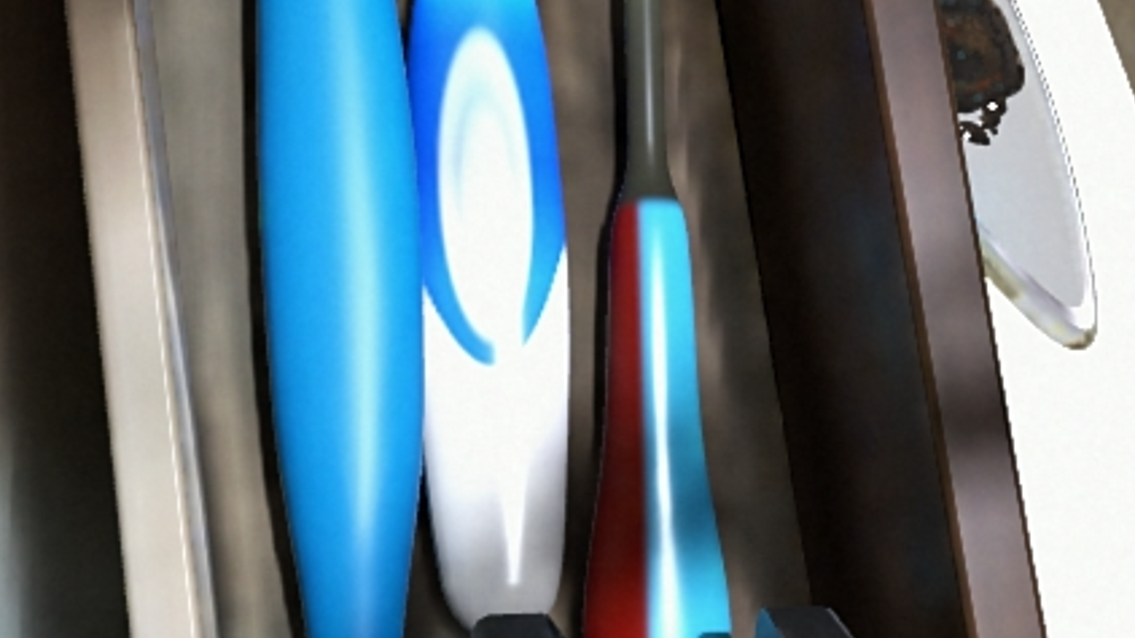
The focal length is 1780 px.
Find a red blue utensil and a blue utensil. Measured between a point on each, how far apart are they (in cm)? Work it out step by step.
Red blue utensil: at (636, 612), depth: about 17.5 cm
Blue utensil: at (364, 348), depth: about 17.5 cm
Gap across the image: about 3.7 cm
Depth gap = 17.5 - 17.5 = 0.0 cm
Straight-line distance = sqrt(gap across the image^2 + depth gap^2) = sqrt(3.7^2 + 0.0^2) = 3.7 cm
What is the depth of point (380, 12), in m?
0.18
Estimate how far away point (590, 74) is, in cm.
18.9
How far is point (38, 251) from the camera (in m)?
0.20
